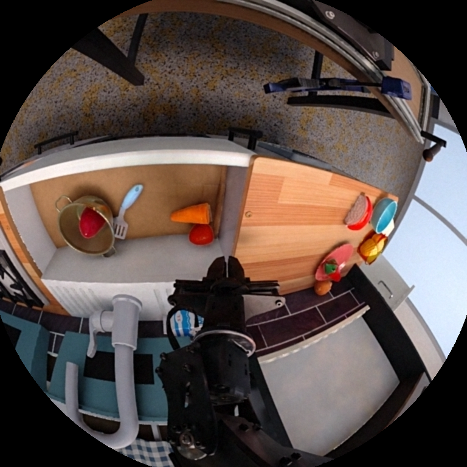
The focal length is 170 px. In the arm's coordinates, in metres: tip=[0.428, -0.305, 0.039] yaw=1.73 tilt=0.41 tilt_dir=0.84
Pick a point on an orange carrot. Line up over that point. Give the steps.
Orange carrot: at (202, 210)
Where the gripper would land: (211, 215)
Offset right in the picture: about -0.016 m
Offset up in the picture: about 0.025 m
Picture right, in the arm's axes = (cos(yaw), sin(yaw)) = (cos(1.73), sin(1.73)) = (-0.159, 0.987)
Picture up, in the arm's axes = (-sin(yaw), cos(yaw)) = (-0.987, -0.159)
Move = offset right * picture right + offset up * picture up = -0.016 * (-0.159, 0.987) + 0.025 * (-0.987, -0.159) = (-0.022, -0.020) m
Target = tip + move = (0.428, -0.305) + (-0.022, -0.020) = (0.406, -0.325) m
Distance to move = sqrt((-0.022)^2 + (-0.020)^2) = 0.030 m
Lined up to begin with (within 0.02 m)? 0.030 >= 0.02, so no
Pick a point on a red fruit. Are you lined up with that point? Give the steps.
Red fruit: at (204, 231)
Where the gripper would land: (211, 215)
Offset right in the picture: about -0.018 m
Offset up in the picture: about -0.009 m
Picture right, in the arm's axes = (cos(yaw), sin(yaw)) = (cos(1.73), sin(1.73)) = (-0.159, 0.987)
Picture up, in the arm's axes = (-sin(yaw), cos(yaw)) = (-0.987, -0.159)
Move = offset right * picture right + offset up * picture up = -0.018 * (-0.159, 0.987) + (-0.009) * (-0.987, -0.159) = (0.012, -0.016) m
Target = tip + move = (0.428, -0.305) + (0.012, -0.016) = (0.440, -0.321) m
Distance to move = sqrt(0.012^2 + (-0.016)^2) = 0.02000 m
Lined up (within 0.02 m)? 0.02000 >= 0.02, so no
